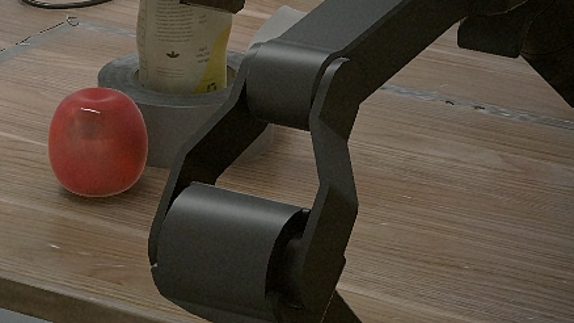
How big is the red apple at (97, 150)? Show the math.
Actual span ≈ 7.9 cm
Endpoints: (97, 88), (97, 196)
Span in the image = 196 − 88 = 108 px
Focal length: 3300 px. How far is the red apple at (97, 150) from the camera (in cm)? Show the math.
Depth = focal length × actual span ÷ span in the image = 3300 × 7.9 ÷ 108 = 241.4 cm
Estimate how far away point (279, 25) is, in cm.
268.1
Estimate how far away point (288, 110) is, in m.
1.54
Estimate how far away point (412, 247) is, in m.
2.30
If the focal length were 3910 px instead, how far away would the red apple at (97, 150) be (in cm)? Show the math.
Depth = focal length × actual span ÷ span in the image = 3910 × 7.9 ÷ 108 = 286.0 cm
